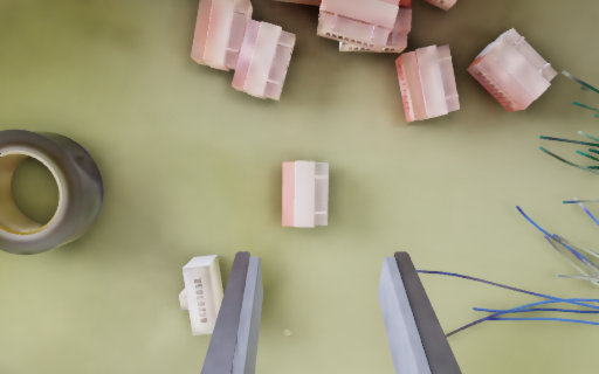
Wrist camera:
The depth at the dark grey tape roll at pixel (15,230) is 163 mm.
The distance from the camera to the connector housing at pixel (261,54) is 156 mm.
The distance from the camera to the spot at (264,64) is 156 mm.
Relative to the camera, the spot at (582,87) sits at a depth of 167 mm.
